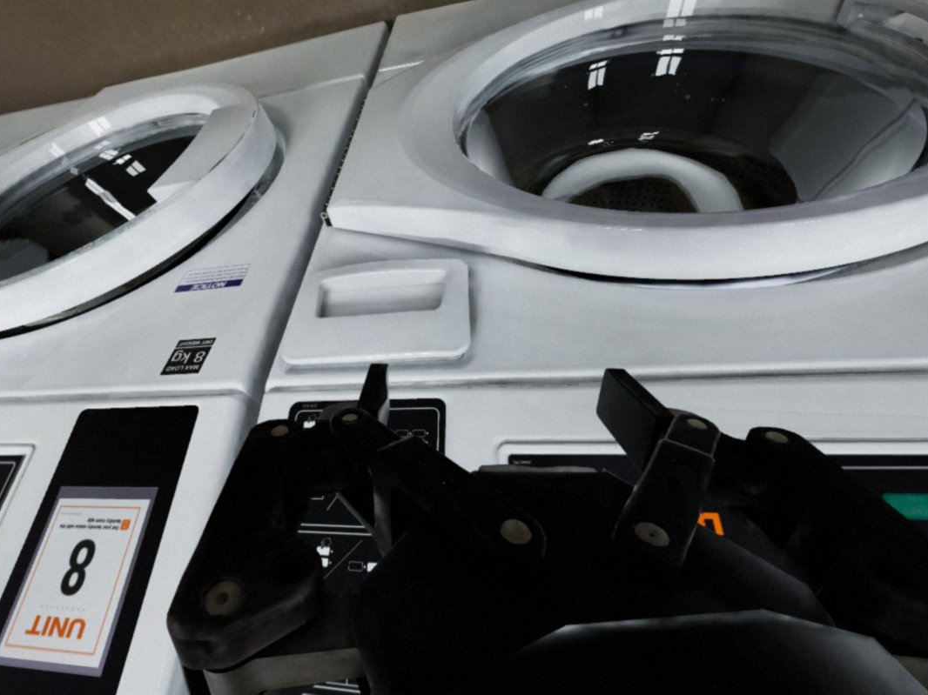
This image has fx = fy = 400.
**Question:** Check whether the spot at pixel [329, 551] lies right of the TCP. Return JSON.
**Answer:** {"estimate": false}

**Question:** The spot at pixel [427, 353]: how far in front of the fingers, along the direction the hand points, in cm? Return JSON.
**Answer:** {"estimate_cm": 8.6}

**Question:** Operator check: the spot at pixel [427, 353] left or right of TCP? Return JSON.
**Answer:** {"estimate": "left"}

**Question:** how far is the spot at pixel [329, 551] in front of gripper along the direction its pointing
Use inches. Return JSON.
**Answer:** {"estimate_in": 0.4}

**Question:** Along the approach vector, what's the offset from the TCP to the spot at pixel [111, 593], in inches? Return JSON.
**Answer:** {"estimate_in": 0.5}

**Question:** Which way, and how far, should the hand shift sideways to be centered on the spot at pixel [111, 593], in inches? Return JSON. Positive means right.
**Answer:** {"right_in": -8.7}

